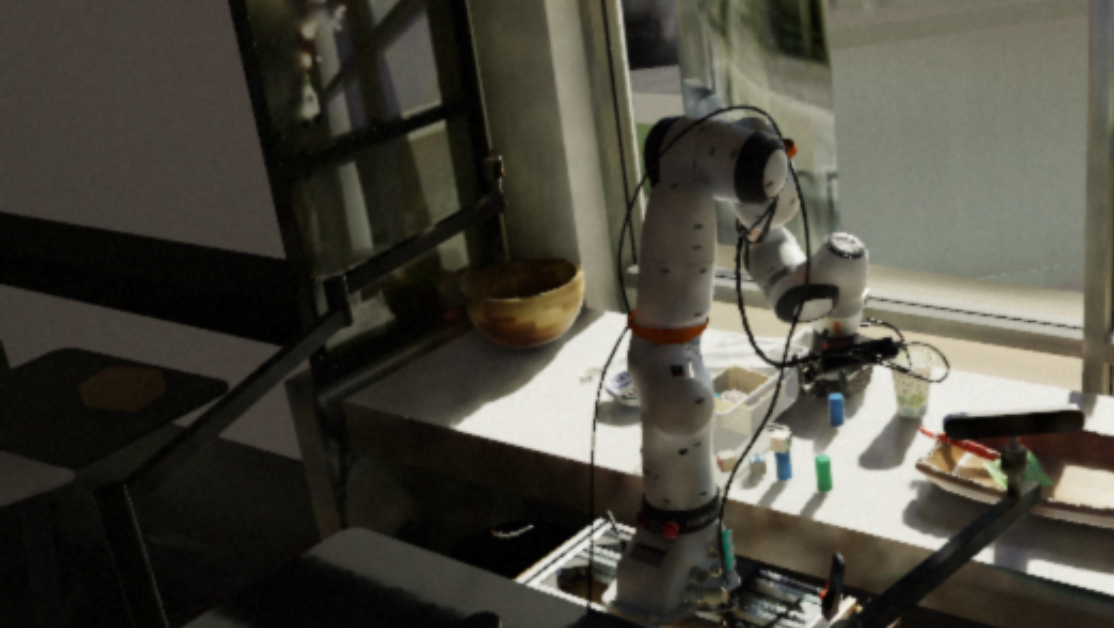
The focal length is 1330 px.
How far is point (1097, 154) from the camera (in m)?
2.581
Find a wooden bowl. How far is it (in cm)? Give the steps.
Position in the image: (532, 319)
Edge pixels: (467, 312), (582, 293)
Apparent span = √((582 − 467)² + (312 − 293)²) = 117 px
Real span ≈ 27.1 cm
Distance = focal length × real span / apparent span = 1330 × 27.1 / 117 = 308.1 cm
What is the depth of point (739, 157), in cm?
184.6
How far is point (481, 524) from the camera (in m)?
3.509
